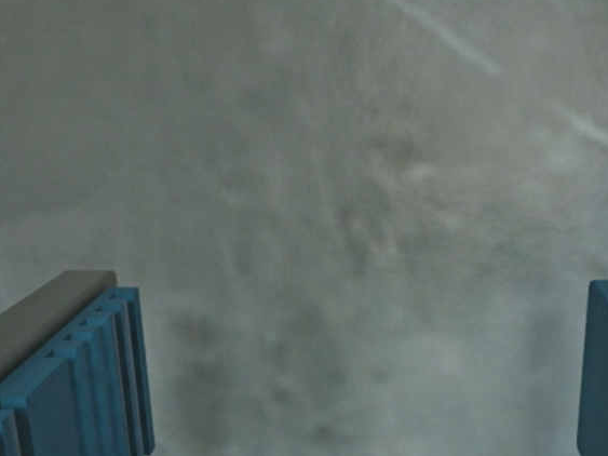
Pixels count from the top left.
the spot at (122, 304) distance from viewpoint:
3 inches
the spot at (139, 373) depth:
4 inches
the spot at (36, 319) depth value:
3 inches
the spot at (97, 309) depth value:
3 inches
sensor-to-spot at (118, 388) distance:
3 inches
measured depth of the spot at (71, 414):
3 inches
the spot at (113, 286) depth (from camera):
4 inches
